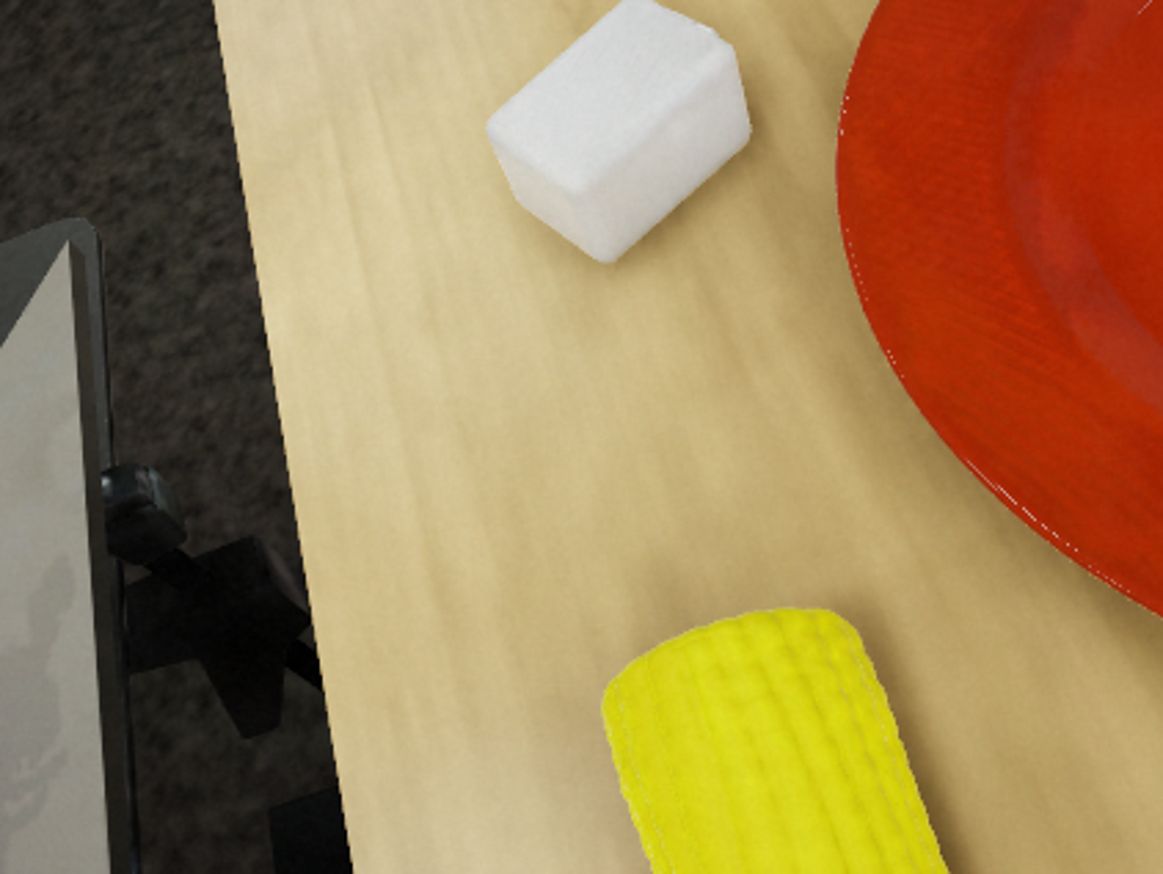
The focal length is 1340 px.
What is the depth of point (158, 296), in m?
1.50
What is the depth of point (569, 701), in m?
0.28
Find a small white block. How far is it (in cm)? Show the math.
Pixel: (643, 158)
Edge pixels: (529, 209), (721, 38)
Apparent size = sqrt((721 - 529)**2 + (209 - 38)**2) = 257 px
Real size ~ 6.2 cm
Distance = focal length * real size / apparent size = 1340 * 6.2 / 257 = 32.3 cm
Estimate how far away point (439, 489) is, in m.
0.31
